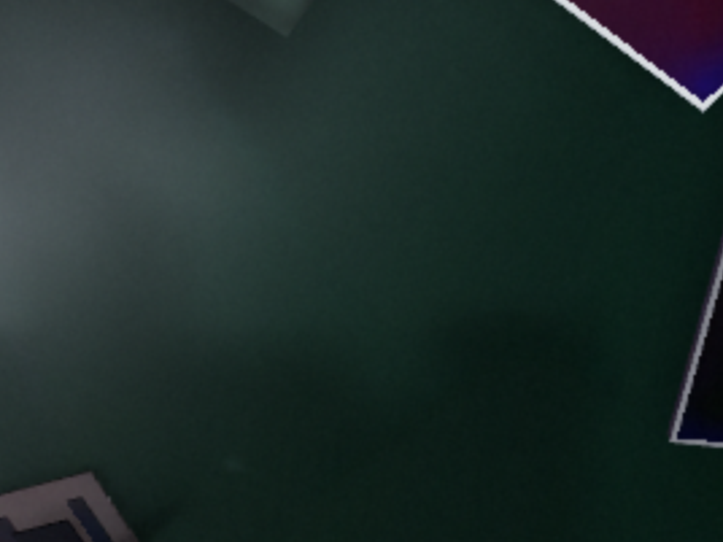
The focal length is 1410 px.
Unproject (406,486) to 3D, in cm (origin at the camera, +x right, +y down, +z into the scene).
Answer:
(0.7, 3.4, 21.9)

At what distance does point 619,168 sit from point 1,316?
90 mm

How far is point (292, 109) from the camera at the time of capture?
183 millimetres

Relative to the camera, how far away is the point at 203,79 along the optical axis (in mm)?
181

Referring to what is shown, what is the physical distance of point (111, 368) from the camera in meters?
0.209

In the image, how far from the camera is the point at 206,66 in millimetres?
180

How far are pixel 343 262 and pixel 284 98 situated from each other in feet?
0.086

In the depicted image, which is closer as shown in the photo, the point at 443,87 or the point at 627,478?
the point at 443,87

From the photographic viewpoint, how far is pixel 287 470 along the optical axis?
0.219 metres

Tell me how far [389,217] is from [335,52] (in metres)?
0.025

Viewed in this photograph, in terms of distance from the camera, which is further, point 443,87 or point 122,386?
point 122,386

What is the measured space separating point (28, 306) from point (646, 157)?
89 millimetres

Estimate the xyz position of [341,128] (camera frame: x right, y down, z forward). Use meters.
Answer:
(-0.003, -0.019, 0.184)

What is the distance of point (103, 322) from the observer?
20.4 centimetres

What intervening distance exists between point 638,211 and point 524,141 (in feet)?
0.062

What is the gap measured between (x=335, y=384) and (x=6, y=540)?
63 mm

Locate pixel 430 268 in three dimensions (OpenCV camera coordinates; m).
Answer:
(0.010, 0.000, 0.195)

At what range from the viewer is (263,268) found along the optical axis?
7.76 inches

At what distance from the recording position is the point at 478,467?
0.709ft

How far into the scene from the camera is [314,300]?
200 millimetres
